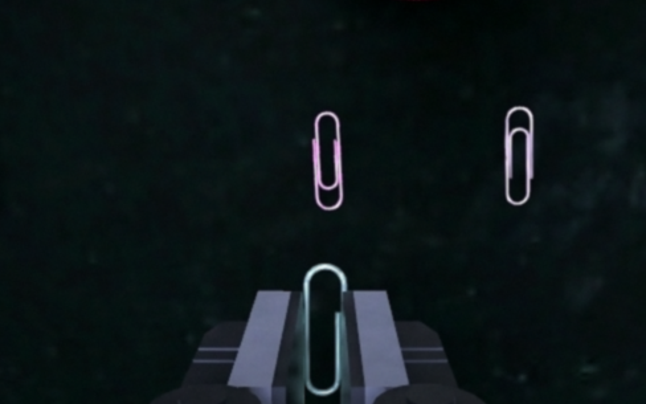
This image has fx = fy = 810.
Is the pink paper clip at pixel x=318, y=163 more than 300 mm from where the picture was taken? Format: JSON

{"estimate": false}

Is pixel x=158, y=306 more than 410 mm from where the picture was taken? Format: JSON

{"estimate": false}

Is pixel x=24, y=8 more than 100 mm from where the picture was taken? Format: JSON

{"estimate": true}

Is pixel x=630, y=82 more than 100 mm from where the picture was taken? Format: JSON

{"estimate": true}

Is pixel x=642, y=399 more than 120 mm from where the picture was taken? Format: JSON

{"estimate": true}

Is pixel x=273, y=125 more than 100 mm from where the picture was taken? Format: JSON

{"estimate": true}

